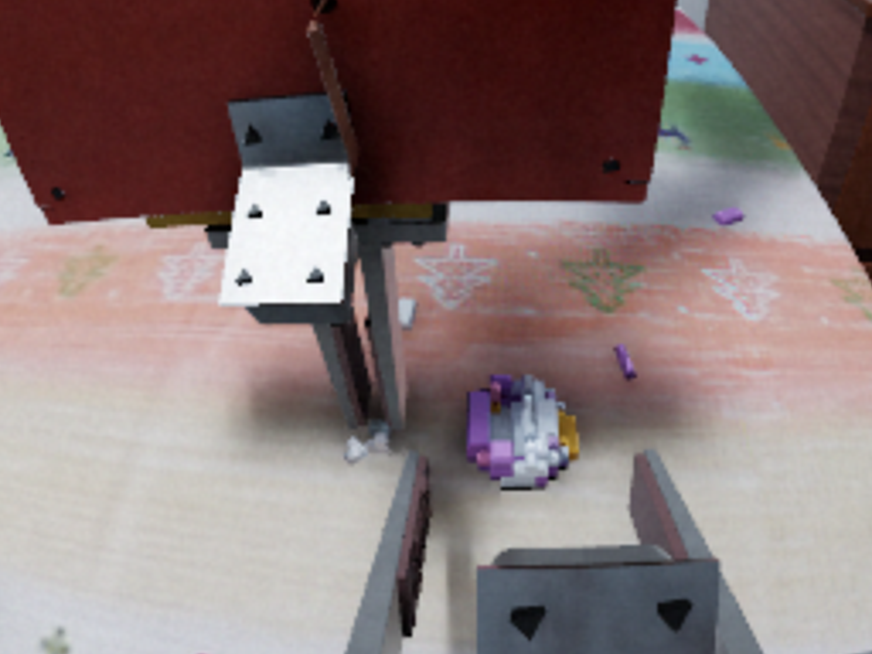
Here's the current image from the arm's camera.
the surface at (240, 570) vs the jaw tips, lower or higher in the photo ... lower
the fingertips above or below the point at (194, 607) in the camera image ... above
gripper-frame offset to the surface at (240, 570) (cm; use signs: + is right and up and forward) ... (-10, -4, 1)
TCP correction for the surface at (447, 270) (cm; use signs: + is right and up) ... (-3, 3)
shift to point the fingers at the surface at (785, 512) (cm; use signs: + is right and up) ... (10, -3)
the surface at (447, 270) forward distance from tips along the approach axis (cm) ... 14
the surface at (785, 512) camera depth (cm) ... 22
